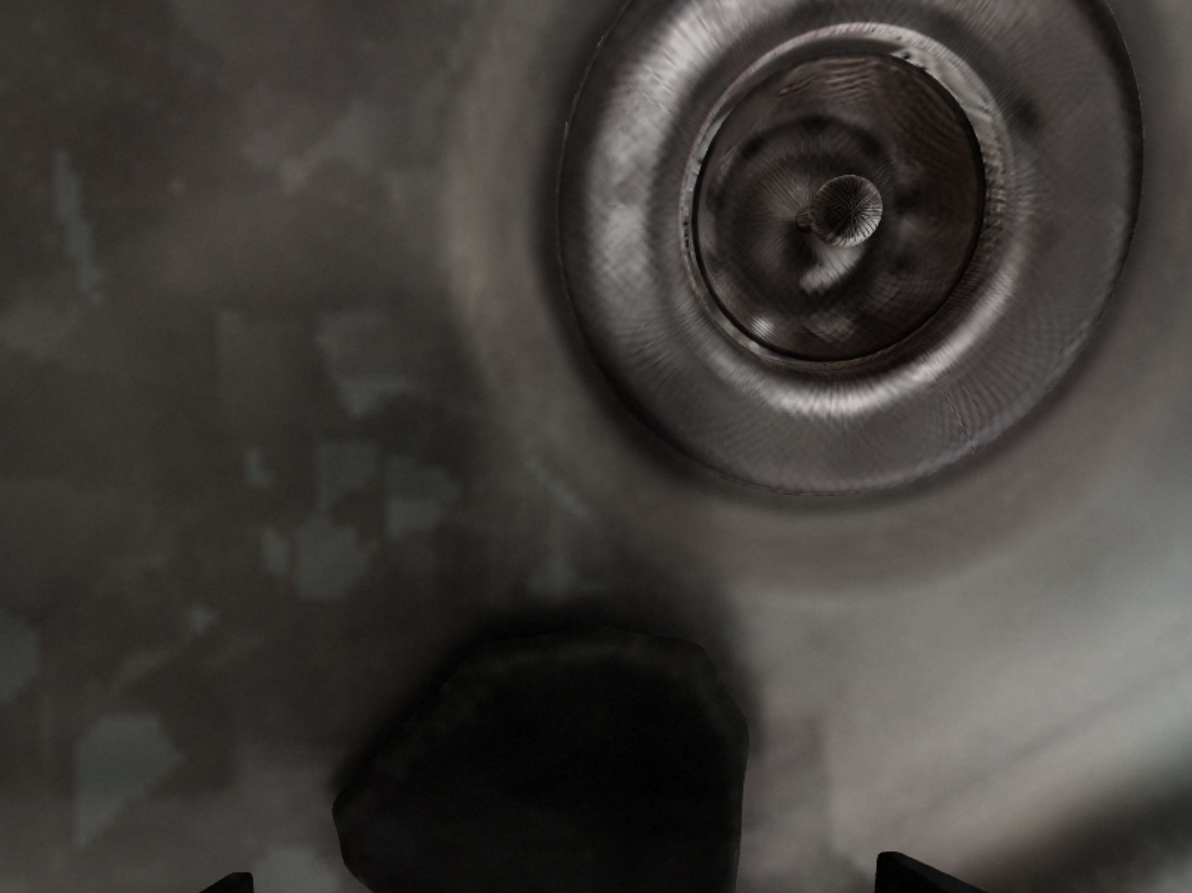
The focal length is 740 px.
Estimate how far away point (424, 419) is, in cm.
11.9
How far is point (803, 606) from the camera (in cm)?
12.9
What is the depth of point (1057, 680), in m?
0.132
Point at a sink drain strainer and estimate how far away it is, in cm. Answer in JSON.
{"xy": [884, 236], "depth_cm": 13.4}
